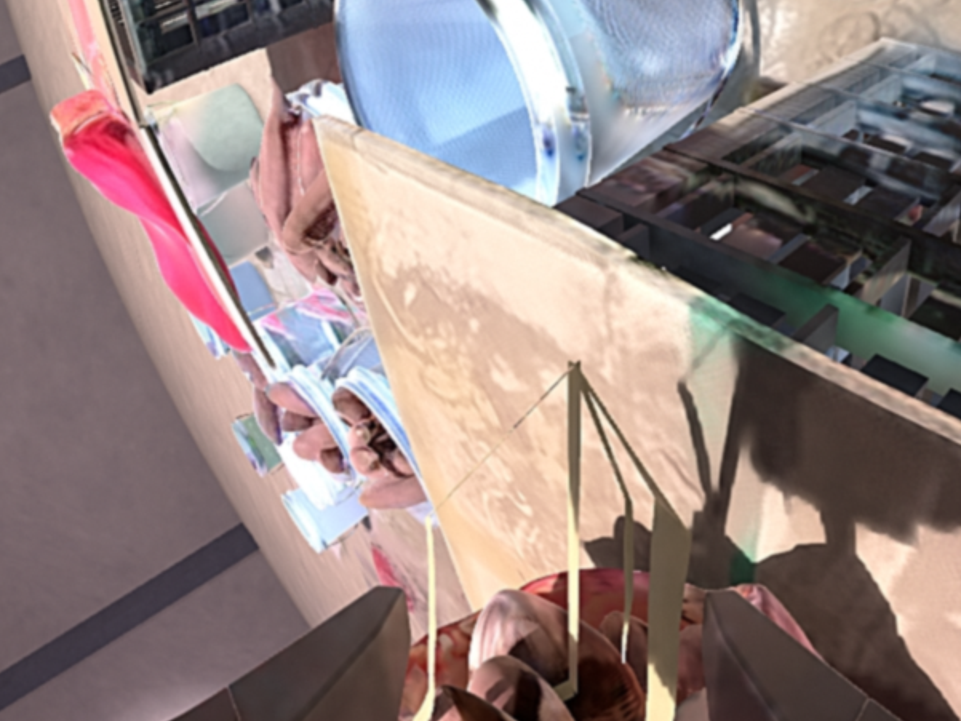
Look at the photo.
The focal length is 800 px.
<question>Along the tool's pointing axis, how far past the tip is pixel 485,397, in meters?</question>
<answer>0.175 meters</answer>
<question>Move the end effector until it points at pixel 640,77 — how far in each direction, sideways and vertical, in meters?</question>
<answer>0.035 meters to the right, 0.090 meters up</answer>
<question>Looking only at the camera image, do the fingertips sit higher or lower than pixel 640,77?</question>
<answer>Lower</answer>
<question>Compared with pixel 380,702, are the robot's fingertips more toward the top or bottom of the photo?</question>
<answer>Top</answer>
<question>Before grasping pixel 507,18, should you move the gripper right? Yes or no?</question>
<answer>No</answer>
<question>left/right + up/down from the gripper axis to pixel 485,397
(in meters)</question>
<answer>0.032 meters to the left, 0.031 meters down</answer>
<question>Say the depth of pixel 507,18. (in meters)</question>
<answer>0.363 meters</answer>
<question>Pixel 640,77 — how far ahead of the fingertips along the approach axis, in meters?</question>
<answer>0.357 meters</answer>
